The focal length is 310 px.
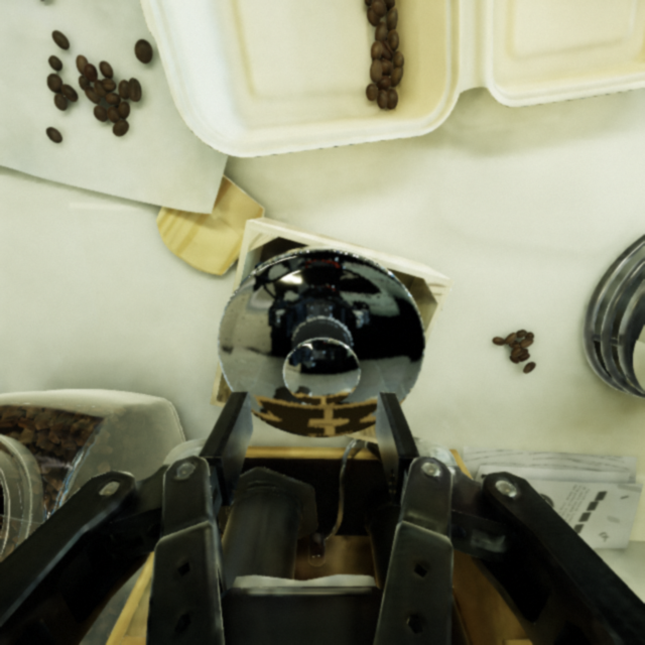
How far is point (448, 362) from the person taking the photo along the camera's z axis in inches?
10.87

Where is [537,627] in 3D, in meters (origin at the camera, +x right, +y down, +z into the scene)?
(0.049, 0.070, 0.070)

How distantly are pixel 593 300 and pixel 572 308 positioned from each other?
0.047ft

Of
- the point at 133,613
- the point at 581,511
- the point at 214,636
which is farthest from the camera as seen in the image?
the point at 581,511

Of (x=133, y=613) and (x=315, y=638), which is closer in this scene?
(x=315, y=638)

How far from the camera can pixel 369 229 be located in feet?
0.776

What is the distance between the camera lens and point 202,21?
0.163m

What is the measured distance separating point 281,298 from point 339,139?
0.306 feet

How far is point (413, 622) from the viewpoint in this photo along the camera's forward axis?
54 mm

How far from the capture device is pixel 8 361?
27.7 cm

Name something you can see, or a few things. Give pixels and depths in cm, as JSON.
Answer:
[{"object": "metal paper towel holder", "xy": [625, 337], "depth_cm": 23.5}, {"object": "silver lid", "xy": [337, 313], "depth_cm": 17.5}]

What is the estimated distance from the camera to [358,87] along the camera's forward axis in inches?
7.79

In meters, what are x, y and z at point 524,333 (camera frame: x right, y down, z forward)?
(0.171, 0.009, 0.259)

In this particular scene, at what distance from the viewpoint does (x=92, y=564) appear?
0.084 m

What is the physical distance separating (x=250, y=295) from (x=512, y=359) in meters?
0.234

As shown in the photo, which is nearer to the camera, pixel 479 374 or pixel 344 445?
pixel 479 374

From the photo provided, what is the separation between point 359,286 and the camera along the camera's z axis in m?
0.171

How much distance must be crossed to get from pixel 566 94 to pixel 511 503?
0.734 feet
